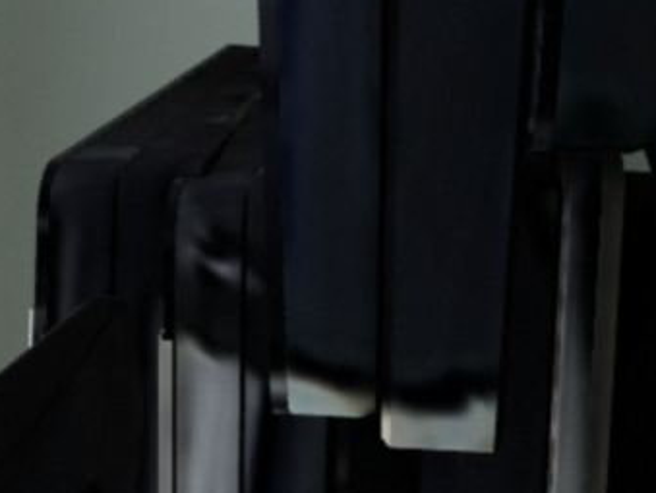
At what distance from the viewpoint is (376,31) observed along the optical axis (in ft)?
0.45

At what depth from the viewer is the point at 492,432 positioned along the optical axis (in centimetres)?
16.5

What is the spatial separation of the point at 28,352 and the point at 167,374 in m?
0.12

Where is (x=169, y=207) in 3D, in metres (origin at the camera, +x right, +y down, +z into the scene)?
(-0.024, -0.006, 0.220)

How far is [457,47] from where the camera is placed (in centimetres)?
13.8

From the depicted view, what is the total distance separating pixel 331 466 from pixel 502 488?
2.7 centimetres

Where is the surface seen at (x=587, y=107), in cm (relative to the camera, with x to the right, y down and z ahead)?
(2.5, -1.3, 13.6)

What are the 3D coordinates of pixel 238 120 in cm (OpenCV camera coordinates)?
(-1.7, -2.5, 28.0)

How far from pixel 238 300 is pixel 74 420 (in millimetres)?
122

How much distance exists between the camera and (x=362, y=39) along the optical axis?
0.14 metres

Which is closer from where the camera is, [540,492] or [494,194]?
[494,194]

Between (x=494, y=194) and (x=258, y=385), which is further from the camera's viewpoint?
(x=258, y=385)

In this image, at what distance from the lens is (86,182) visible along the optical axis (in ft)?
0.76

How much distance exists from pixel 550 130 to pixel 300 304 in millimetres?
35

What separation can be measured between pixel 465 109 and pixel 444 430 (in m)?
0.04

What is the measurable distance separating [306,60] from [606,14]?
0.096ft

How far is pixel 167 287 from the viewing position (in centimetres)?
22.2

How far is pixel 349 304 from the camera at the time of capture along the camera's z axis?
15.5 cm

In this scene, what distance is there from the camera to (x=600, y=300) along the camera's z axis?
22.2 cm

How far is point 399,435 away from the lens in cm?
16.6
